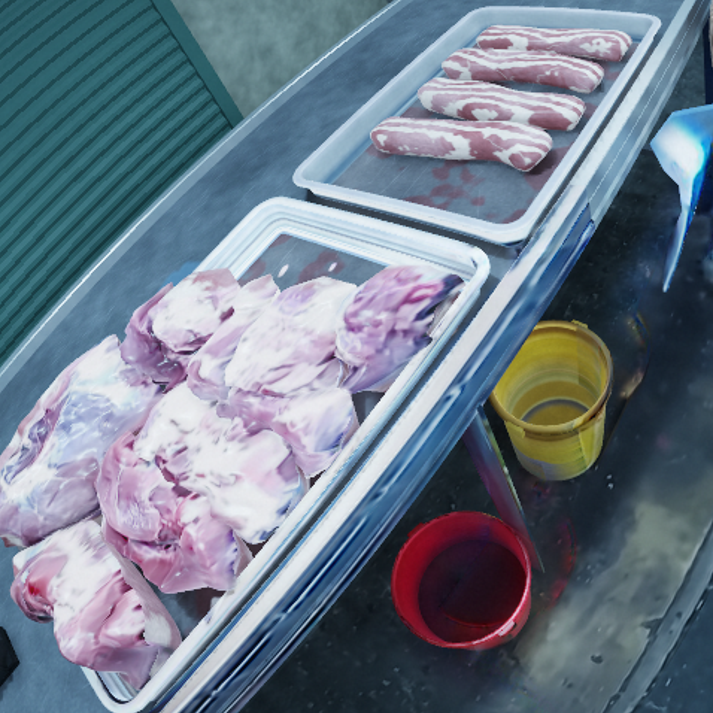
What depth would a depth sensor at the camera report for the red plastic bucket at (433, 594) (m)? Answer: 1.026m
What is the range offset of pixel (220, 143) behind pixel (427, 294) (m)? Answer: 0.530m
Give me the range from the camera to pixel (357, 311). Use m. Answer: 0.504m
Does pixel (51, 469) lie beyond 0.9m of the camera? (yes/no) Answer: no
